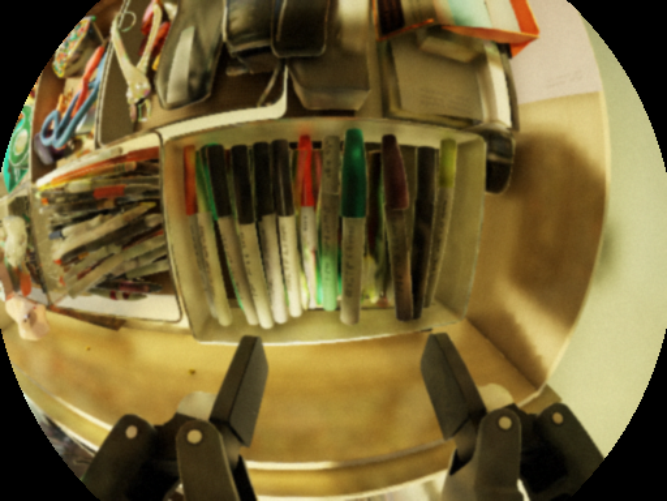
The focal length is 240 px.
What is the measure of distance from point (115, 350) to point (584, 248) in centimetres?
43.0

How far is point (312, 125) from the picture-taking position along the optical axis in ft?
0.441

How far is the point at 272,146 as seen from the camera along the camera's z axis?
0.138 metres

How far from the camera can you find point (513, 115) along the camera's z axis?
12.9cm

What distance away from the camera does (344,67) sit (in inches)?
4.62

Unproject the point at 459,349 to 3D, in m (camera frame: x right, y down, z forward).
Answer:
(0.124, 0.097, 0.195)

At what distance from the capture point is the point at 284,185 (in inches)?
5.76

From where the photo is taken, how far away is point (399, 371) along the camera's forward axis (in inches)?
6.98

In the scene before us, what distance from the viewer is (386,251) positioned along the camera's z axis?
0.607 feet

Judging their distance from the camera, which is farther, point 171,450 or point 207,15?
point 207,15

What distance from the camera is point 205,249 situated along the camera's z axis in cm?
15.3

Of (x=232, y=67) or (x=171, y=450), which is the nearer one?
(x=171, y=450)

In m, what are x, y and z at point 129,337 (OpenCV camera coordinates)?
(-0.237, 0.101, 0.189)

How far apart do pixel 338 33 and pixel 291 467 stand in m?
0.281

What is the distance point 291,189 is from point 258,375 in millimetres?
114

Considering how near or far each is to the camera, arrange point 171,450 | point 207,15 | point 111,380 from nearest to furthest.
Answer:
point 171,450
point 207,15
point 111,380

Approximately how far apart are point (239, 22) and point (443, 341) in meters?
0.199
